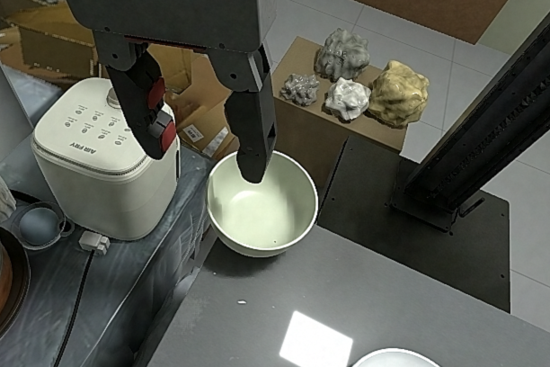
Query: Set the gripper width for the white lumpy chunk near 350,97: how wide is it?
Result: 144 mm
Query: Tell me which of the pale green bowl near 293,203 and the white lumpy chunk near 350,97 is more distant from the lens.
Result: the white lumpy chunk
